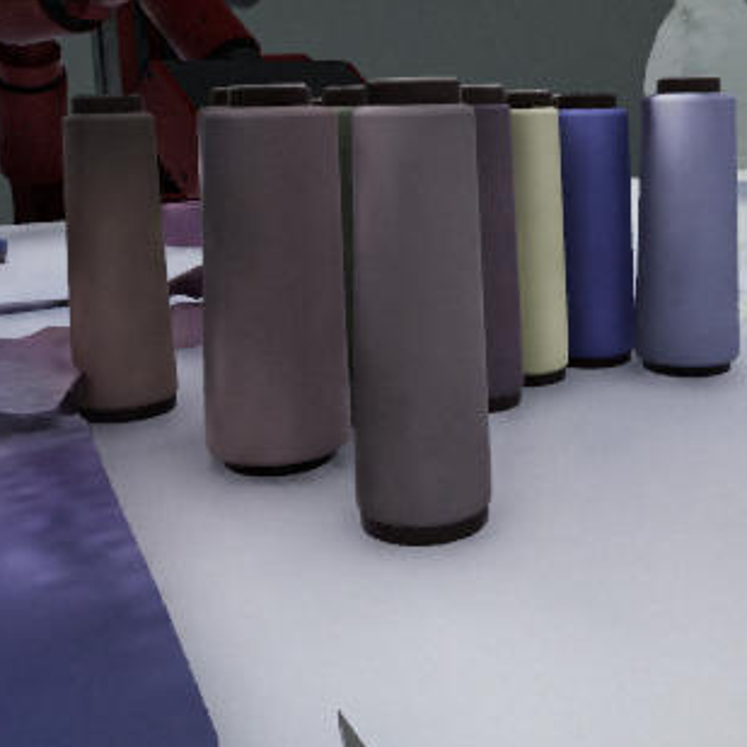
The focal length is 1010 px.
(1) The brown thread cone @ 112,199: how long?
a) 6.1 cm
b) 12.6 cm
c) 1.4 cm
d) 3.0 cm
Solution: b) 12.6 cm
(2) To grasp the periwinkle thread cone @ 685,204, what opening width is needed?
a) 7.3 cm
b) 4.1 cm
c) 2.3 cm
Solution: b) 4.1 cm
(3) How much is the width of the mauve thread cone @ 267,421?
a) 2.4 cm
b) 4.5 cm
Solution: b) 4.5 cm
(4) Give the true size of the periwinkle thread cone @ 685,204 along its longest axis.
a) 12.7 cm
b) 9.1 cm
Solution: a) 12.7 cm
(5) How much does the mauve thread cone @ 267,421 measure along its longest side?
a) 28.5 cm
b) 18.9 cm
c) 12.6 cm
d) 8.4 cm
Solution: c) 12.6 cm
